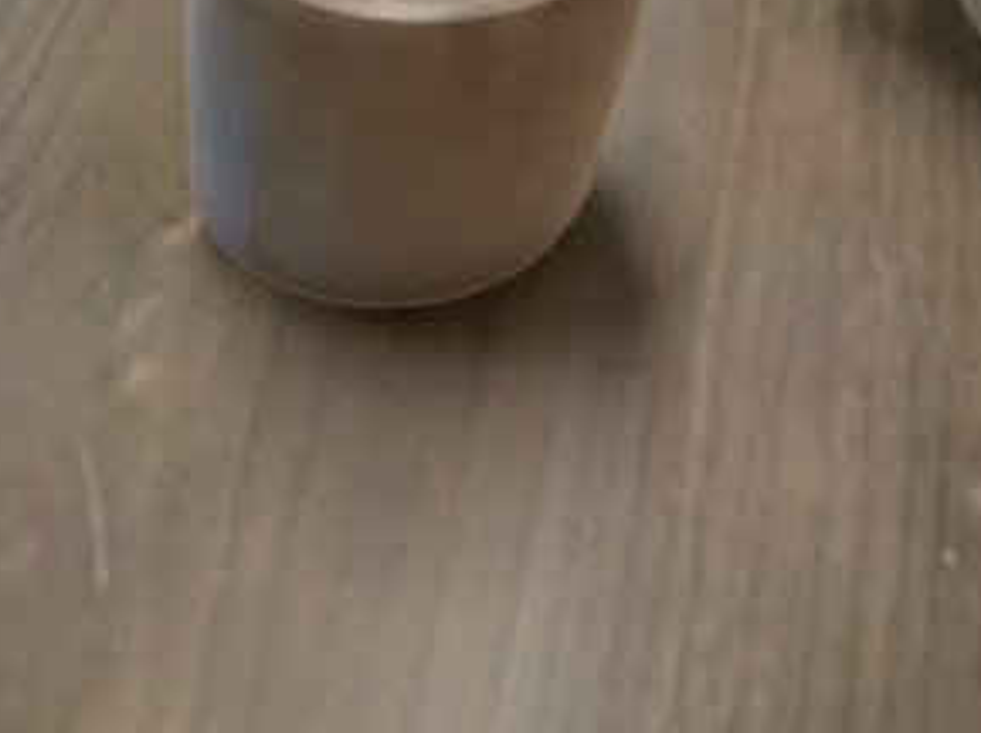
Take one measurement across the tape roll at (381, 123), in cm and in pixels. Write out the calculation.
Real span ~ 5.4 cm
Edge pixels: (187, 30), (637, 30)
Apparent span = 637 - 187 = 450 px
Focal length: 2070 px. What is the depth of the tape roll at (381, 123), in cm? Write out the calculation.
Distance from the camera = focal length * real span / apparent span = 2070 * 5.4 / 450 = 24.8 cm
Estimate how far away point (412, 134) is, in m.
0.24
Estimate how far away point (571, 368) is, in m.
0.26
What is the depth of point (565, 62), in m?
0.24
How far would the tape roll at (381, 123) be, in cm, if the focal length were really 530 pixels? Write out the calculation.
Distance from the camera = focal length * real span / apparent span = 530 * 5.4 / 450 = 6.4 cm
